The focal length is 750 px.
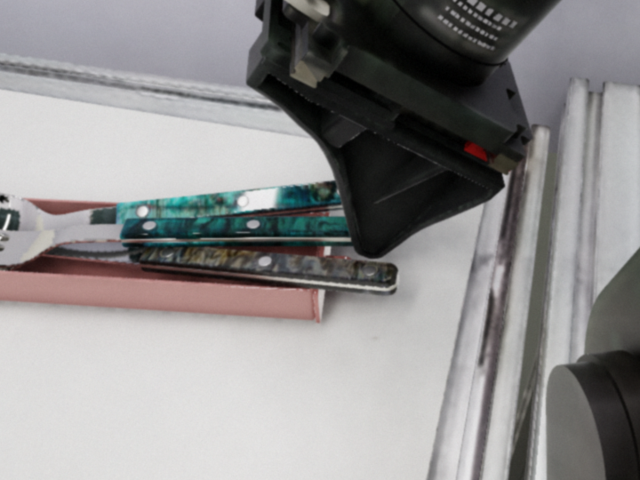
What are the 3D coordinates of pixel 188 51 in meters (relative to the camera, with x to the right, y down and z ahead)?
(-0.090, -0.129, 0.510)

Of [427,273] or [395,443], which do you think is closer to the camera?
[395,443]

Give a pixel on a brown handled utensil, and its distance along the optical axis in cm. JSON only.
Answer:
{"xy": [295, 271], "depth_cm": 31.7}

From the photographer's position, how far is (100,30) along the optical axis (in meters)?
0.52

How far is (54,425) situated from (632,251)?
0.27 m

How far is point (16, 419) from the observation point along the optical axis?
0.31 m

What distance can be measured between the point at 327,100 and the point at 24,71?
0.34 m

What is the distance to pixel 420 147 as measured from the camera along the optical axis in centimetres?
25.6

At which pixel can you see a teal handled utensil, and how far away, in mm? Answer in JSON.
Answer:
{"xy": [31, 245], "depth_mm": 347}

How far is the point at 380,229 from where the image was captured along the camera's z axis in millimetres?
319

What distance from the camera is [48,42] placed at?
53.9 centimetres

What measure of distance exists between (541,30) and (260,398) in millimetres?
265

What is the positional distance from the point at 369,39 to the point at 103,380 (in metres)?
0.19

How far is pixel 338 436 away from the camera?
11.81 inches

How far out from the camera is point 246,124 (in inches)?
17.67

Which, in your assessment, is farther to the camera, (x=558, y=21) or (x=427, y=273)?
(x=558, y=21)

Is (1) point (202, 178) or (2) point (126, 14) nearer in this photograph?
(1) point (202, 178)

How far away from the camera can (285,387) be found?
316 millimetres

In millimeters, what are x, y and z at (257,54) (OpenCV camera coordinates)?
(-20, -59, 238)
